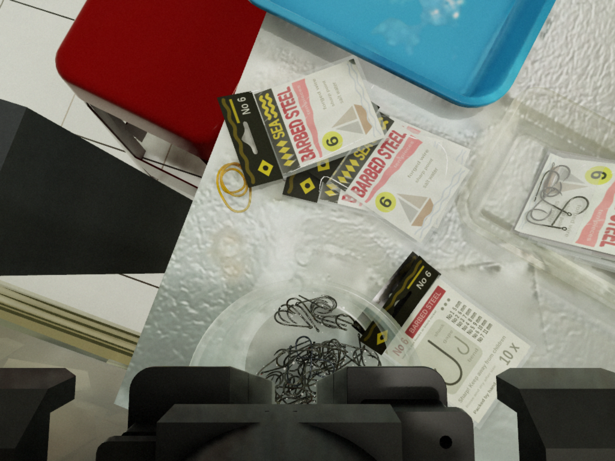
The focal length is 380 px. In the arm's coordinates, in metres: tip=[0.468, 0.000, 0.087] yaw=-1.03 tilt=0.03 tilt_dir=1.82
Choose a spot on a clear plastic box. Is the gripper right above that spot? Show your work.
Clear plastic box: at (548, 116)
Going straight down, the gripper lands at: (303, 351)
Gap right in the image ≈ 0.175 m
Gap up in the image ≈ 0.165 m
Image right, in the arm's axes = (cos(yaw), sin(yaw)) = (cos(-1.03), sin(-1.03)) = (0.515, -0.857)
Image up, in the arm's axes = (-sin(yaw), cos(yaw)) = (0.857, 0.515)
Move = gap right · image right + gap up · image up = 0.175 · (0.515, -0.857) + 0.165 · (0.857, 0.515) = (0.232, -0.065) m
Target = tip + move = (0.468, 0.000) + (0.232, -0.065) = (0.700, -0.065) m
Length of the move = √(0.232² + (-0.065)²) = 0.241 m
Lined up (within 0.02 m)? 0.241 ≥ 0.02, so no
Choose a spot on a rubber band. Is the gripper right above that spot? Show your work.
Rubber band: at (227, 191)
Going straight down, the gripper lands at: (303, 351)
Gap right in the image ≈ -0.056 m
Gap up in the image ≈ 0.115 m
Image right, in the arm's axes = (cos(yaw), sin(yaw)) = (cos(-1.03), sin(-1.03)) = (0.515, -0.857)
Image up, in the arm's axes = (-sin(yaw), cos(yaw)) = (0.857, 0.515)
Move = gap right · image right + gap up · image up = -0.056 · (0.515, -0.857) + 0.115 · (0.857, 0.515) = (0.070, 0.107) m
Target = tip + move = (0.468, 0.000) + (0.070, 0.107) = (0.538, 0.107) m
Length of the move = √(0.070² + 0.107²) = 0.128 m
Lined up (within 0.02 m)? 0.128 ≥ 0.02, so no
